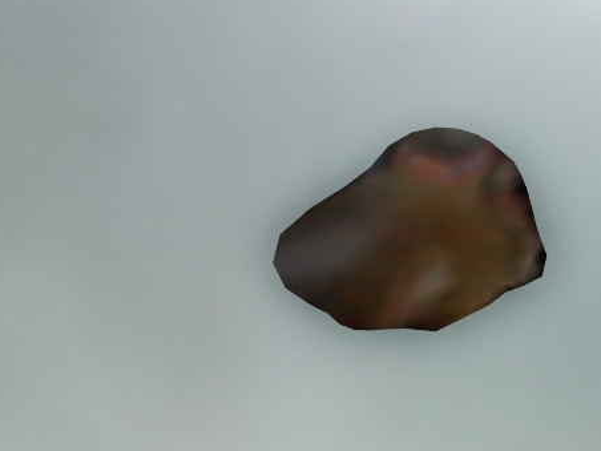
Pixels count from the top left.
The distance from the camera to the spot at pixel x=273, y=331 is 17 centimeters.
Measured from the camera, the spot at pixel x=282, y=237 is 16 centimeters away.
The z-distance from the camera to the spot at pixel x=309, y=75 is 16 centimeters.
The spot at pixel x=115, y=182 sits 17 centimeters from the camera.
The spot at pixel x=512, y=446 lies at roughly 17 centimeters from the camera.
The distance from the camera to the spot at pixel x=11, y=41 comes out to 17 centimeters.
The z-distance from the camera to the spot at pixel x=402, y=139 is 16 centimeters.
